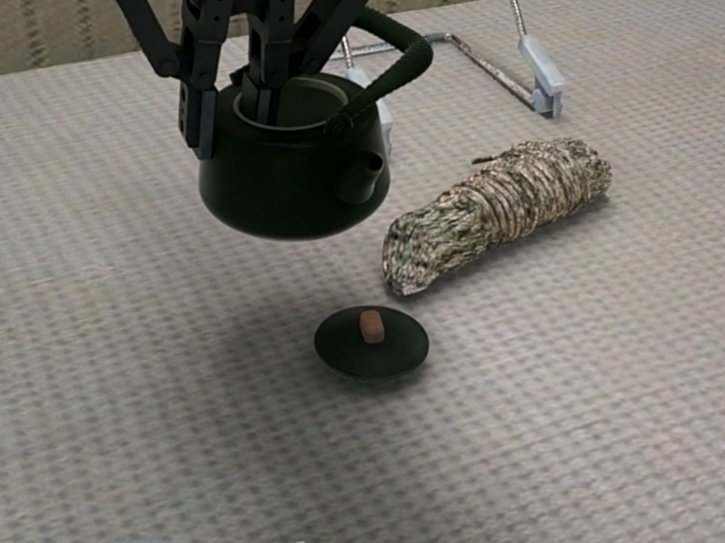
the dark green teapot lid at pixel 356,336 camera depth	56 centimeters
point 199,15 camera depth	49 centimeters
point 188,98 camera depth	50 centimeters
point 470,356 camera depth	58 centimeters
